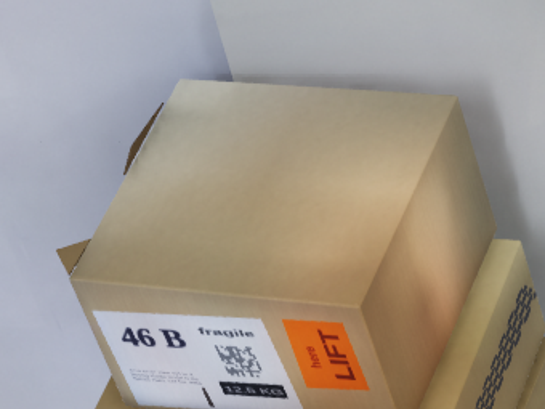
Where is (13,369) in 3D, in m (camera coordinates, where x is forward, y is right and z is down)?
(2.819, -0.253, 0.162)

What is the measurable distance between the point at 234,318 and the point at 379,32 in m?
0.305

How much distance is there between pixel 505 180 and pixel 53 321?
1.665ft

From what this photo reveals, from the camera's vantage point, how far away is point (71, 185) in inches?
103.55

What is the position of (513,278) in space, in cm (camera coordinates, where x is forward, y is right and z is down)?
(241.5, 20.2, 6.2)

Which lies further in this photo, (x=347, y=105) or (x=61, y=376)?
(x=61, y=376)

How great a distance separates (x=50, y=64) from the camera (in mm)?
2537

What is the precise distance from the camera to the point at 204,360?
2.317 meters

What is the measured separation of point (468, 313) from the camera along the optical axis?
2379 mm

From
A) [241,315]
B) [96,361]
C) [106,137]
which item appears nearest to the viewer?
[241,315]

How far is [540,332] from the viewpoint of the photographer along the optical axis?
8.147ft

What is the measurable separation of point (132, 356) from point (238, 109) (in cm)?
22.6

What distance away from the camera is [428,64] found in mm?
2428

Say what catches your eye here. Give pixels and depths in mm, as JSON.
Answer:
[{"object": "brown cardboard box", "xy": [244, 242], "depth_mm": 2280}]

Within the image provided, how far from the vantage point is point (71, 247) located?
7.651ft

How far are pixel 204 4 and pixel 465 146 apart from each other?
262mm

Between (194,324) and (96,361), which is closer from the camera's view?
(194,324)

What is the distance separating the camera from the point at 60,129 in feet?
8.486
